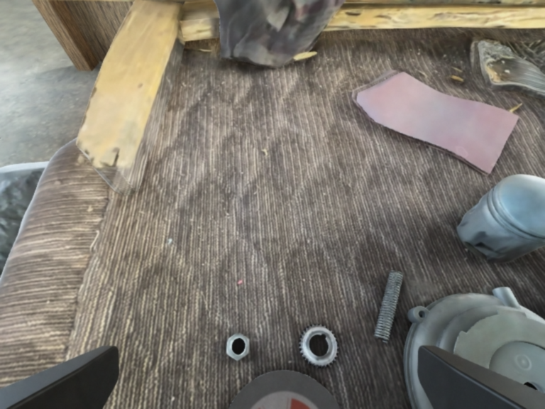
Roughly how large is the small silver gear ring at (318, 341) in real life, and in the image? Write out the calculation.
Physical size ≈ 3.4 cm
Edge pixels: (299, 346), (338, 346)
Size in the image = 338 − 299 = 39 px
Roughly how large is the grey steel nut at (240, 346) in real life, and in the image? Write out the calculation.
Physical size ≈ 2.0 cm
Edge pixels: (226, 346), (249, 346)
Size in the image = 249 − 226 = 23 px
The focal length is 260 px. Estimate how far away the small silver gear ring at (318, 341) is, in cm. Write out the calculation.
Depth = focal length × physical size ÷ size in the image = 260 × 3.4 ÷ 39 = 22.7 cm
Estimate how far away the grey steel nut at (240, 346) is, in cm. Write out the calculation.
Depth = focal length × physical size ÷ size in the image = 260 × 2.0 ÷ 23 = 22.6 cm
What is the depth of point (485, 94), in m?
0.368
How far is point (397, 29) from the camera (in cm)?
43.5
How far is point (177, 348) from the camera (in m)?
0.226
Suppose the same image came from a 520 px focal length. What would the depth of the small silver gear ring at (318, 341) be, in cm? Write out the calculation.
Depth = focal length × physical size ÷ size in the image = 520 × 3.4 ÷ 39 = 45.3 cm
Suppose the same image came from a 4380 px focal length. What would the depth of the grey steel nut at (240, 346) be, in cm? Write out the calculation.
Depth = focal length × physical size ÷ size in the image = 4380 × 2.0 ÷ 23 = 380.9 cm
